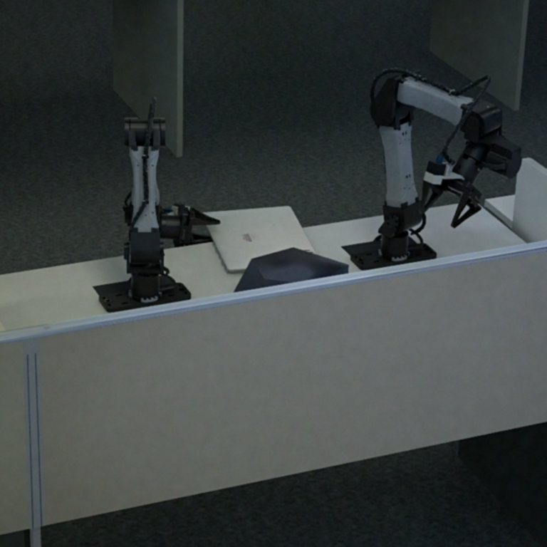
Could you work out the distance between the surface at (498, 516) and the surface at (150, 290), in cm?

122cm

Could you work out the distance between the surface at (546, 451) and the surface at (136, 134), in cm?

130cm

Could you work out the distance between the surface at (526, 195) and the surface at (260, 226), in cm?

64cm

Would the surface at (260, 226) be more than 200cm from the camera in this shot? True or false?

True

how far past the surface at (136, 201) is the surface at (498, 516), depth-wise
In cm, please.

65cm

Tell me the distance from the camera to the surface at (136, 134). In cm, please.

419cm

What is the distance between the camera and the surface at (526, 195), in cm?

450cm

